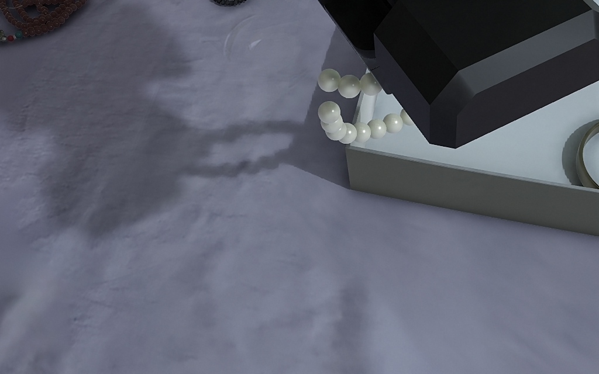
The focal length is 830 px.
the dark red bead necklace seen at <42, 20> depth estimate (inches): 22.6
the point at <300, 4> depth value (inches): 22.5
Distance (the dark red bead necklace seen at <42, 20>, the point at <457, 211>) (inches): 12.4
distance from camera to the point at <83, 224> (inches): 18.7
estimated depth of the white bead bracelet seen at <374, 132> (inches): 16.0
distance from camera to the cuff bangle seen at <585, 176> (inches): 18.0
